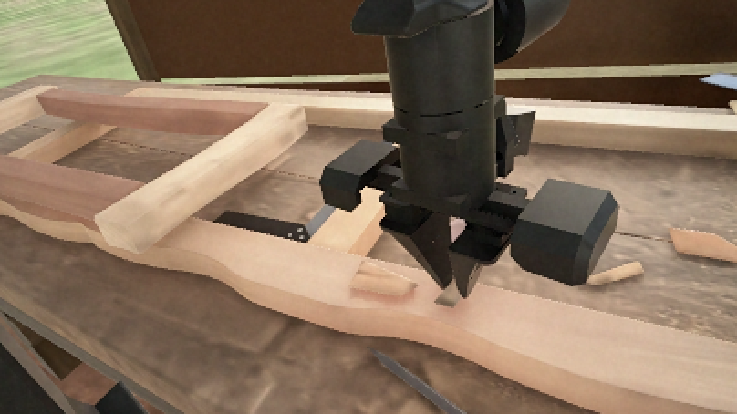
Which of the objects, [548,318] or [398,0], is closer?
[398,0]

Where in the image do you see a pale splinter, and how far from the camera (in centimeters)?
[621,274], 39.4 centimeters

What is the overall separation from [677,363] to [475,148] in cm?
18.4

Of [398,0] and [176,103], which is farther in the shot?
[176,103]

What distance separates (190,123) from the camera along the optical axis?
2.261ft

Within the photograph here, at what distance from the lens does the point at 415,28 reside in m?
0.207

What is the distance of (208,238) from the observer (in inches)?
18.77

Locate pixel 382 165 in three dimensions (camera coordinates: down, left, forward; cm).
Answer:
(-3.0, -1.0, 33.4)

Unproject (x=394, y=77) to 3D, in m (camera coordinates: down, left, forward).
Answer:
(-0.068, -0.014, 0.249)

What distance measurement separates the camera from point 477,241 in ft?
0.958

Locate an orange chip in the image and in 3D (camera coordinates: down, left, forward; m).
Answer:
(695, 239), at (0.028, -0.282, 0.413)

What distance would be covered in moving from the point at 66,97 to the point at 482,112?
856mm

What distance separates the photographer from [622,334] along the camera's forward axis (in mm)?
313

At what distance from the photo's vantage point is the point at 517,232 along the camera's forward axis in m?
0.254

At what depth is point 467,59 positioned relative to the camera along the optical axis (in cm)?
23.1

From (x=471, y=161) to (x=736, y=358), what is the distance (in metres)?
0.202

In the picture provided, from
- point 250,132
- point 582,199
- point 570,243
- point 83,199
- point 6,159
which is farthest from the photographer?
point 6,159

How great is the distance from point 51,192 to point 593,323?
1.899 feet

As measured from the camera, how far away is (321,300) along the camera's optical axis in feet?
1.247
